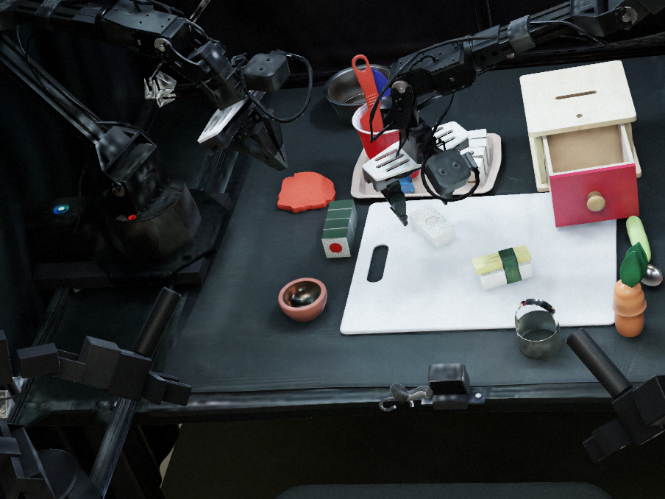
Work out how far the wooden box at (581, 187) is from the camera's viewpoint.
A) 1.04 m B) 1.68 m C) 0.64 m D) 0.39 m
B) 1.68 m
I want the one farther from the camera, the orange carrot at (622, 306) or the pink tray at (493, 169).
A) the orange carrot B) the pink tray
B) the pink tray
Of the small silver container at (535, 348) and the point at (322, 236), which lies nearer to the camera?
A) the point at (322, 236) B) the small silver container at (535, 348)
B) the small silver container at (535, 348)
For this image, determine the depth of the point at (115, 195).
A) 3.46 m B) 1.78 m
B) 1.78 m
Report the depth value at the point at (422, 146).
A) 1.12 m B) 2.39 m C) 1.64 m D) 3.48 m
C) 1.64 m
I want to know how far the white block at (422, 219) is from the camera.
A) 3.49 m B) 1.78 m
B) 1.78 m
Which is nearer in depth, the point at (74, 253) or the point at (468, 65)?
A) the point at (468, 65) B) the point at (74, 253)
A) the point at (468, 65)
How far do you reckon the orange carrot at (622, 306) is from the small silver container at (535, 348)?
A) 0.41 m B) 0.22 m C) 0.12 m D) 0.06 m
C) 0.12 m
